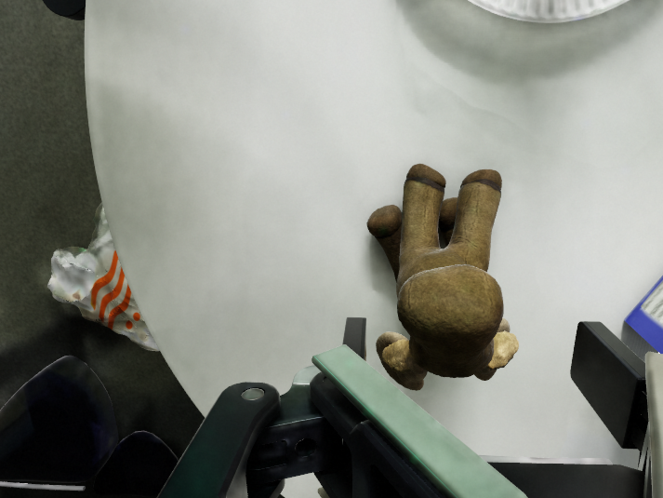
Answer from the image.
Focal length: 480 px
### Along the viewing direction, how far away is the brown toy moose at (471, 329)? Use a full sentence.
Seen from the camera, the brown toy moose at (471, 329) lies at a depth of 206 mm.

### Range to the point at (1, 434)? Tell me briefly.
The camera depth at the point at (1, 434) is 1532 mm.

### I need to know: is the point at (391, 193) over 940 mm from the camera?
no

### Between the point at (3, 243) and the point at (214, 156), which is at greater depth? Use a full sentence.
Comparing how far the point at (3, 243) and the point at (214, 156) are from the camera, the farther is the point at (3, 243).

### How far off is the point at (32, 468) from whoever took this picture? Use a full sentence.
Relative to the camera, the point at (32, 468) sits at a depth of 1552 mm.

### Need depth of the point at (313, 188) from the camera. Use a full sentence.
Looking through the camera, the point at (313, 188) is about 381 mm away.

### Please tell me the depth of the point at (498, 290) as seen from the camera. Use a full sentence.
Along the camera's viewing axis, the point at (498, 290) is 213 mm out.

